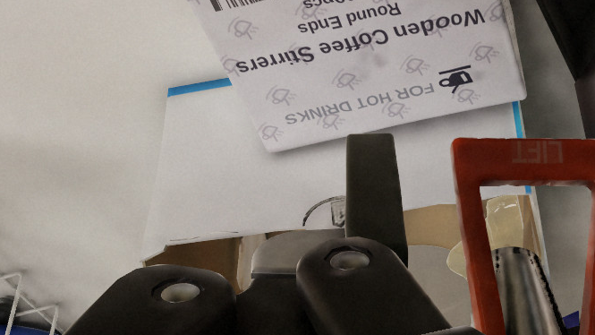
Along the gripper's pointing direction, how far is the fingertip plane from the white printed box located at column 316, row 20? (in metres) Round it. Answer in JSON.
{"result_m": 0.35}
Along the gripper's pointing direction, how far is the fingertip plane from the spot at pixel column 446, row 164? (in metres) Round it. Answer in JSON.
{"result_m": 0.36}
Which side would I find the white printed box located at column 316, row 20 on relative to my fingers, left or right? Answer in JSON.
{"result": "left"}
